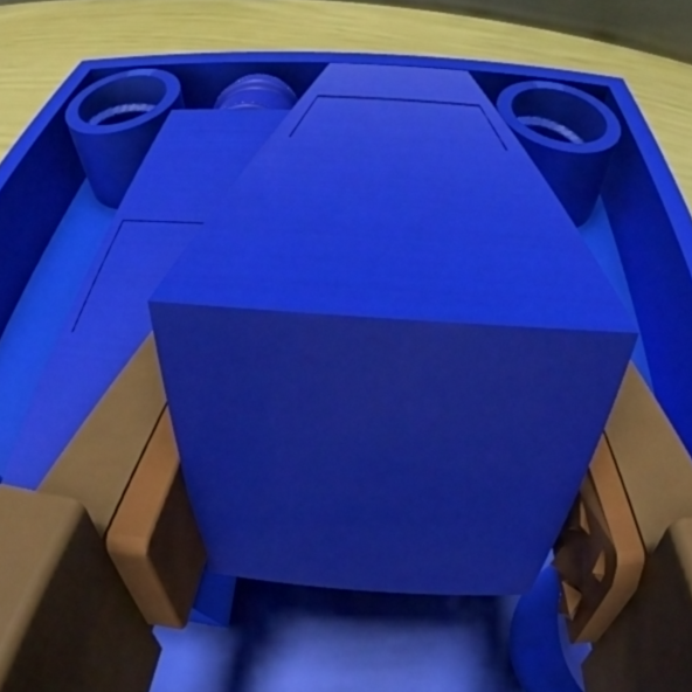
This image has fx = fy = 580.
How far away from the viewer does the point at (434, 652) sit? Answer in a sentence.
The depth is 85 millimeters.
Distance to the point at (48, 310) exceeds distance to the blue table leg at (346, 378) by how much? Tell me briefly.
Roughly 90 millimeters.
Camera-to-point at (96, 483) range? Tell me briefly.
Roughly 39 millimeters from the viewpoint.
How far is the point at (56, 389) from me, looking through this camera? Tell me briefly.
About 79 millimeters from the camera.
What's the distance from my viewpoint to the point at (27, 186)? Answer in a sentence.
The camera is 124 millimeters from the point at (27, 186).
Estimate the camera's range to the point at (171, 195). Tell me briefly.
Close to 102 millimeters.
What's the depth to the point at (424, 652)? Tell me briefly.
About 85 millimeters from the camera.
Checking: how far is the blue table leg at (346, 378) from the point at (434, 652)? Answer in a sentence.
It comes to 71 millimeters.
